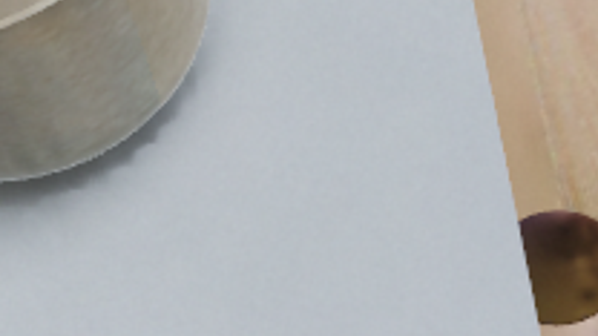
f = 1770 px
- Would you say the point at (x=168, y=50) sits under 100 cm away from the camera? True or false?
- true
- the depth at the point at (x=110, y=107)? Answer in a sentence.
- By my estimate, the point at (x=110, y=107) is 72.9 cm from the camera.
- Tell me how far into the scene the point at (x=145, y=119) sits, measured from the camera. Tell me briefly.
- The depth of the point at (x=145, y=119) is 75.3 cm.
- How far apart, point to point, are the point at (x=130, y=12) and the point at (x=185, y=61)? Answer in a sentence.
- The point at (x=130, y=12) and the point at (x=185, y=61) sit about 5.9 cm from each other.
- Range to the point at (x=53, y=81)? Answer in a sentence.
- Looking through the camera, the point at (x=53, y=81) is about 69.9 cm away.
- How far from the camera would you say the point at (x=130, y=12) is? Answer in a sentence.
- The z-distance from the camera to the point at (x=130, y=12) is 70.2 cm.
- What distance separates the point at (x=185, y=61) from the camera? Answer in a sentence.
- By my estimate, the point at (x=185, y=61) is 75.6 cm from the camera.
- The point at (x=119, y=119) is less than 160 cm from camera, true? True or false?
- true
